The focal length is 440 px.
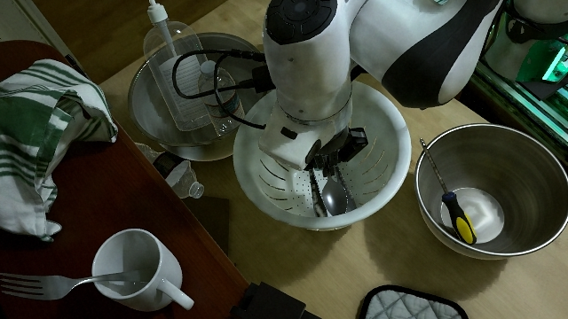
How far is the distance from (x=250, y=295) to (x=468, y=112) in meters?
0.554

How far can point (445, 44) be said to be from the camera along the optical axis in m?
0.396

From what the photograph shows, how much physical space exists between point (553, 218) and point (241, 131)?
0.479m

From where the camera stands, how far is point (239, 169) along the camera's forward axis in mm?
656

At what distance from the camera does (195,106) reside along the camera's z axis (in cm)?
83.9

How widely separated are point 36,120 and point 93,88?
153 millimetres

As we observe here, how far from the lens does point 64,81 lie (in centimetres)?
75.1

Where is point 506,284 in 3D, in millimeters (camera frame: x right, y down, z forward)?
(342, 193, 678)

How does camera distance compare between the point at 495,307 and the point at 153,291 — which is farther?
the point at 495,307

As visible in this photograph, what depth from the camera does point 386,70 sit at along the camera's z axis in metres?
0.437

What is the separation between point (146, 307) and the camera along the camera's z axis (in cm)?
52.0

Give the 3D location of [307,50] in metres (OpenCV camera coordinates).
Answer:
(0.021, -0.100, 0.402)

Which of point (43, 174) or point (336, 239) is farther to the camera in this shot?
point (336, 239)

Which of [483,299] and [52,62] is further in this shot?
[52,62]

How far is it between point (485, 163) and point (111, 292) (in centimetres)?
60.8

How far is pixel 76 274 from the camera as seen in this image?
0.604 m

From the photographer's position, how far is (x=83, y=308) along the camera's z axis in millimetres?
579
